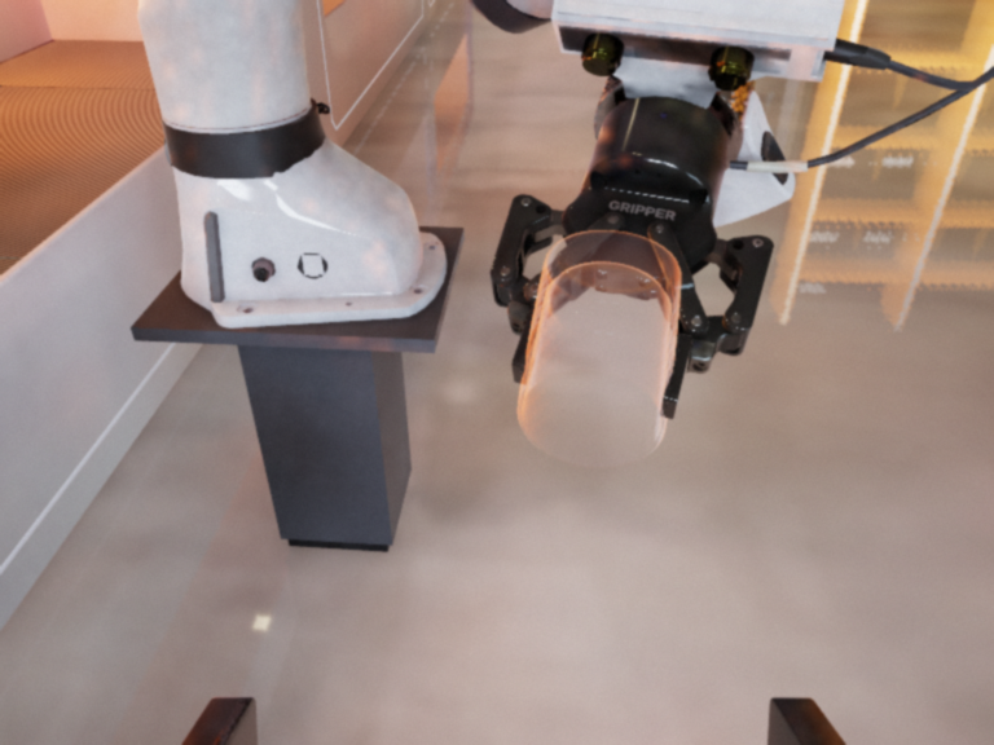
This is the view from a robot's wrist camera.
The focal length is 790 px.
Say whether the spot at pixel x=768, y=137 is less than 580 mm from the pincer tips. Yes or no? Yes
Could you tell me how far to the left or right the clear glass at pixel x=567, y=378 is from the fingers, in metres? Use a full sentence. To be in line with the clear glass at pixel x=567, y=378, the fingertips should slide 0.029 m right.
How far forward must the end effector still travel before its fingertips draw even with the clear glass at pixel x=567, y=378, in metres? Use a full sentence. To be level with the clear glass at pixel x=567, y=378, the gripper must still advance 0.220 m.
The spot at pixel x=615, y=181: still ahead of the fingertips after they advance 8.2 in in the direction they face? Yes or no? Yes
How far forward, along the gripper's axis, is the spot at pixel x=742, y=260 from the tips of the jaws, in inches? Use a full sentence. Ignoring sideways offset, the spot at pixel x=742, y=260 is ahead of the fingertips along the gripper's axis by 10.6 in.
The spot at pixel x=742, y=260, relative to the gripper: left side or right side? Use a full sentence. From the hand's current position, the spot at pixel x=742, y=260 is to the right.
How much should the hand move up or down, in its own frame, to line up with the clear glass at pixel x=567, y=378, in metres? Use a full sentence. The up/down offset of the clear glass at pixel x=567, y=378 from the tool axis, in the gripper frame, is 0.028 m up.
